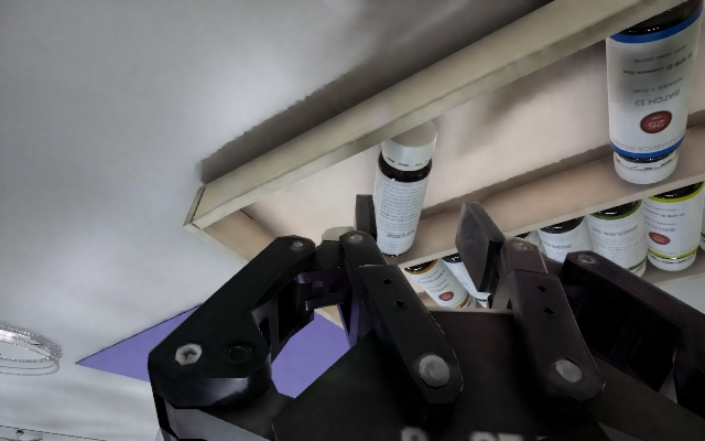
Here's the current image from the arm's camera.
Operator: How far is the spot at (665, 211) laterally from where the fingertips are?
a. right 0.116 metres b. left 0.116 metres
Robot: a
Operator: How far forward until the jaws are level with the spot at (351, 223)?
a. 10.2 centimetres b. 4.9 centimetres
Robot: b
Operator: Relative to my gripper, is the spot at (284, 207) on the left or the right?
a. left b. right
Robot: a
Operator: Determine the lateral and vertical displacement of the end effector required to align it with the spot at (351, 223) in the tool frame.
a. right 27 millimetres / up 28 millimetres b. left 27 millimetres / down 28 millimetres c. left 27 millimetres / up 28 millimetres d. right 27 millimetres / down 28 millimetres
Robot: b
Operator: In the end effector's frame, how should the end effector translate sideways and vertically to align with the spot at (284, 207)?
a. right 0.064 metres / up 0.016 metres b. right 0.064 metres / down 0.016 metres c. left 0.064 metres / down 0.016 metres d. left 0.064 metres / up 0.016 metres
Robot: c
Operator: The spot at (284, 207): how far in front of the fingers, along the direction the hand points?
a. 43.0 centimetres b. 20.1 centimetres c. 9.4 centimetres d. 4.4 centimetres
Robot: d
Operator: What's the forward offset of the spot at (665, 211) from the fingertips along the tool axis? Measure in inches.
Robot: 0.3 inches
